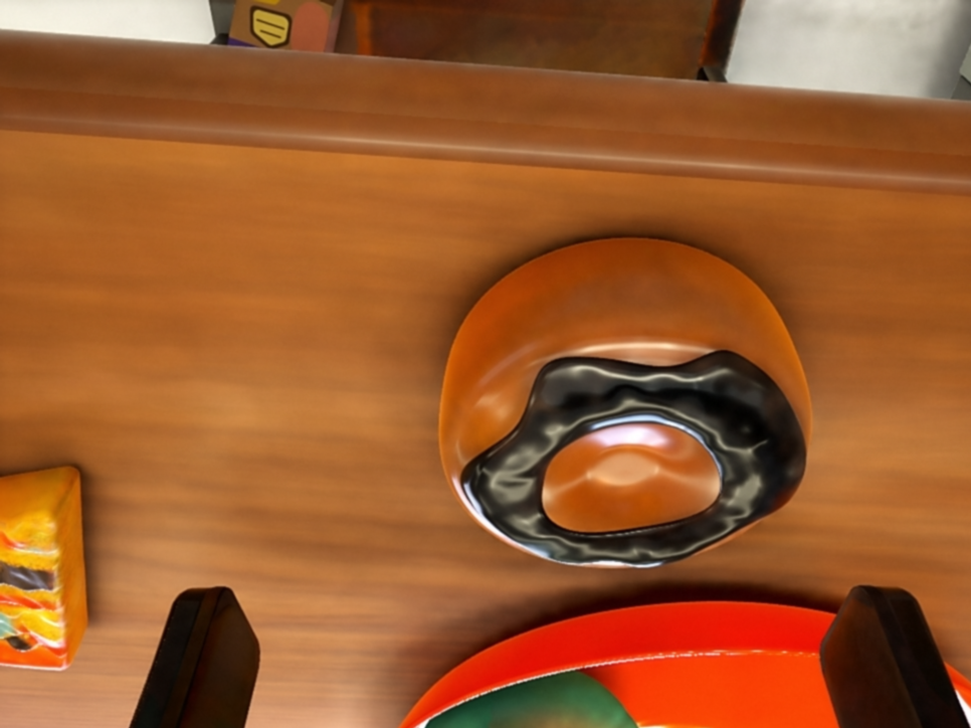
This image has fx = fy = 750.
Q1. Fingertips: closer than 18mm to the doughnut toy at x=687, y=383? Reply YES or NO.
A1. NO

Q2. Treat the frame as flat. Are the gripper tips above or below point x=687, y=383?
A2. below

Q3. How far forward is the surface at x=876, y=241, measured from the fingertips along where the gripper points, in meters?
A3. approximately 0.032m

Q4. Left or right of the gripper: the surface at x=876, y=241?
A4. right

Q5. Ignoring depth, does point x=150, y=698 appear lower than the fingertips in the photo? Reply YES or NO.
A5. YES

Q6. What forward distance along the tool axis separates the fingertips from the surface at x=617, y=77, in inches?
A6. approximately 1.9in

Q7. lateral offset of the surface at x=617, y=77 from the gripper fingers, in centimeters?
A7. right 1.2cm

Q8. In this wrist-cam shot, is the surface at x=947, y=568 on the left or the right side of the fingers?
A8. right

